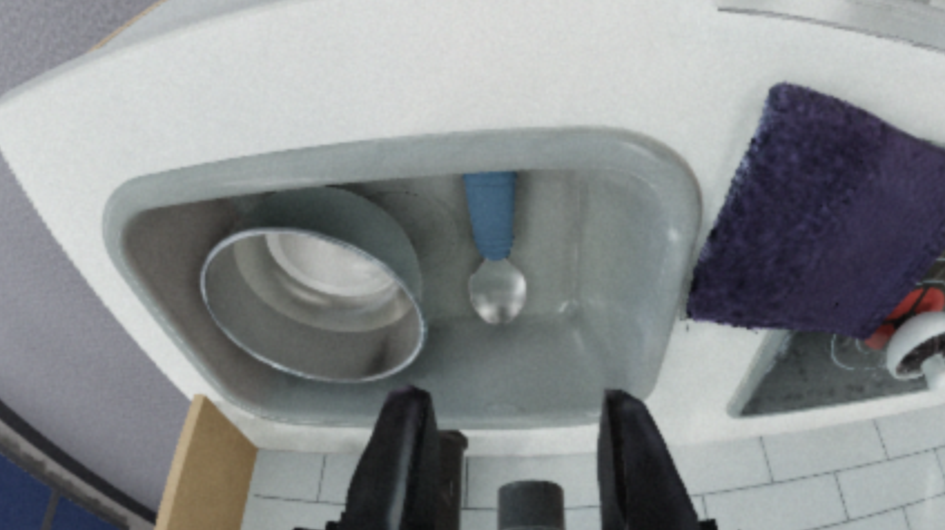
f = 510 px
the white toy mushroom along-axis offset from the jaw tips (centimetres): 5.7
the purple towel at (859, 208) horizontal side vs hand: right
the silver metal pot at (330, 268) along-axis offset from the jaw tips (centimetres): 14.3
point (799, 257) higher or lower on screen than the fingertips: higher
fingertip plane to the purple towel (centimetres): 5.6
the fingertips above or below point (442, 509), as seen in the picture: above
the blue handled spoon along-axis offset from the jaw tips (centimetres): 12.1
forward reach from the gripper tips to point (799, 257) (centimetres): 6.1
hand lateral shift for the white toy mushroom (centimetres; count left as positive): -19.3
